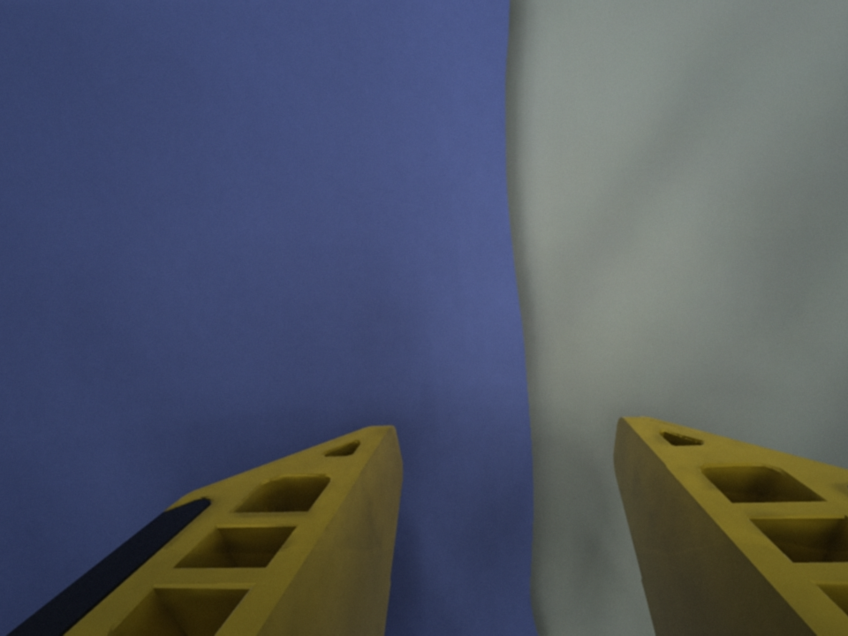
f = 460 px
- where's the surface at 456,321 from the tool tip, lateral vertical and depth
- 1.1 centimetres to the left, 1.1 centimetres up, 2.9 centimetres forward
